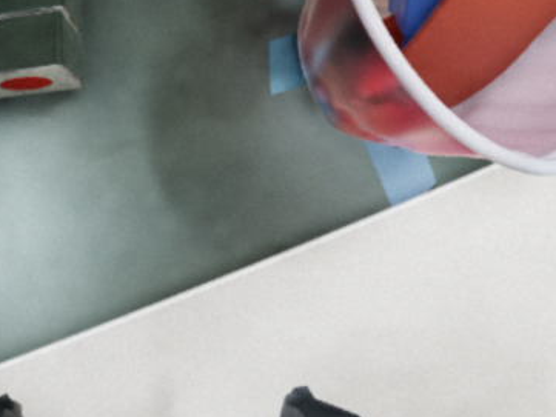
Comparing the spot at pixel (100, 370) and the red plastic cup located at (545, 96), the more distant object is the spot at pixel (100, 370).
In the real scene, the red plastic cup located at (545, 96) and the sushi slice located at (53, 43) are separated by 16.4 centimetres, point to point.
In camera coordinates, the spot at pixel (210, 19) has a depth of 20.1 centimetres.
